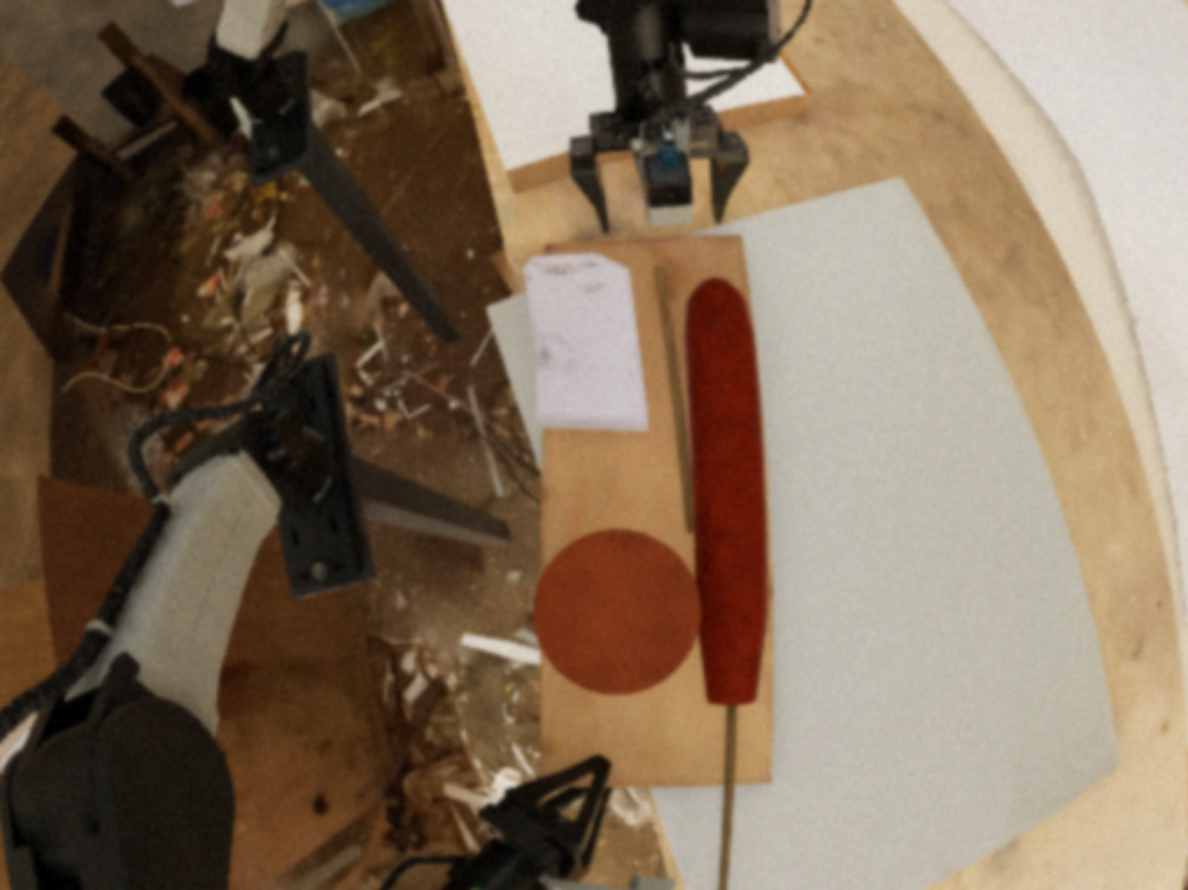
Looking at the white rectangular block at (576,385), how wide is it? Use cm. 7.7
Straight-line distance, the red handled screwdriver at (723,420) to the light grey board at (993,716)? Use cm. 35.0
